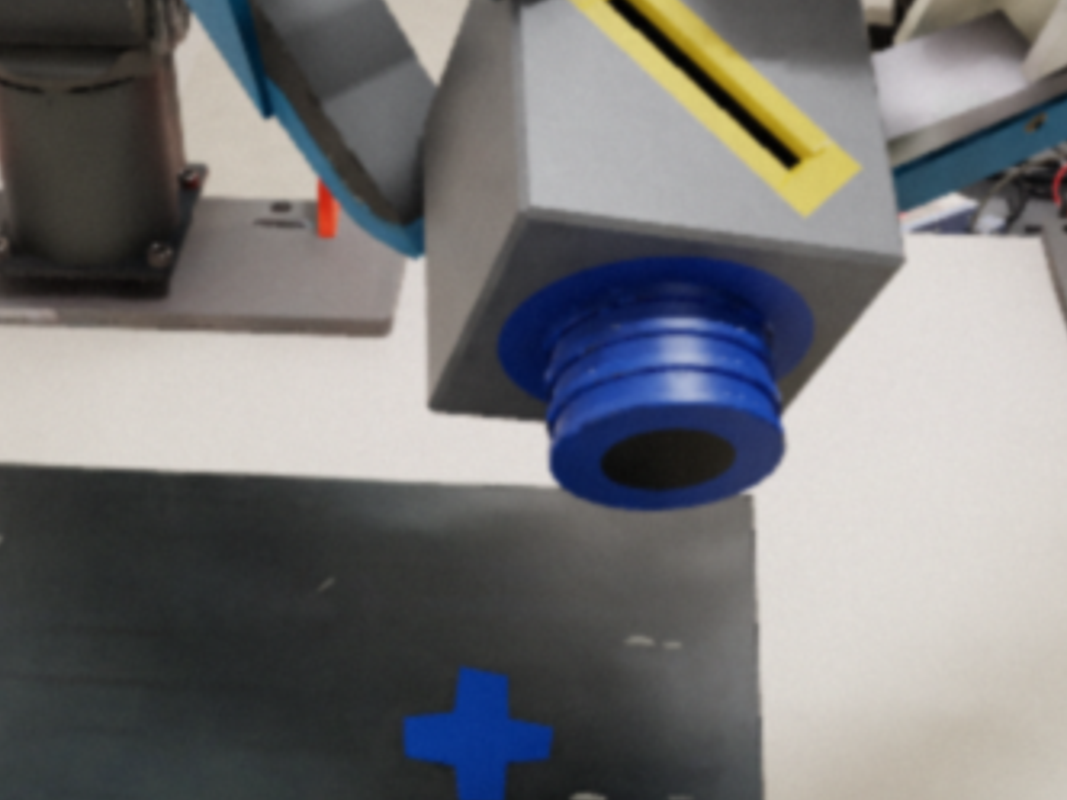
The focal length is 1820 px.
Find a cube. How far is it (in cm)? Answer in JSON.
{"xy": [689, 133], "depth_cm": 31.4}
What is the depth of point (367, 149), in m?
0.376
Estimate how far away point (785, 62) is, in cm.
33.1
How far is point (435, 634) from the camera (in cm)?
41.4
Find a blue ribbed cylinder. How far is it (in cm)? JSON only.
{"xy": [689, 393], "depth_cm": 30.4}
